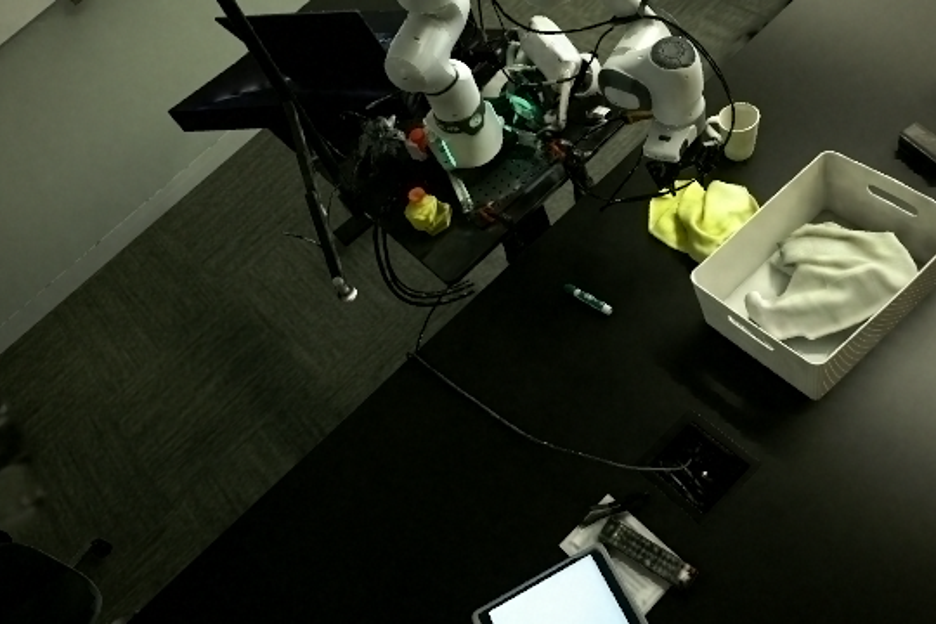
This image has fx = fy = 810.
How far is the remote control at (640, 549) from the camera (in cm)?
135.0
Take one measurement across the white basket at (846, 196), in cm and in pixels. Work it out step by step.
Physical size: about 40.8 cm
Edges: (741, 349), (908, 187)
Size in pixels = sqrt((908 - 741)^2 + (349 - 187)^2) = 233 px
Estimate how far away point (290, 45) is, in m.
2.018
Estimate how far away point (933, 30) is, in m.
1.804
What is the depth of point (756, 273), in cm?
163.6
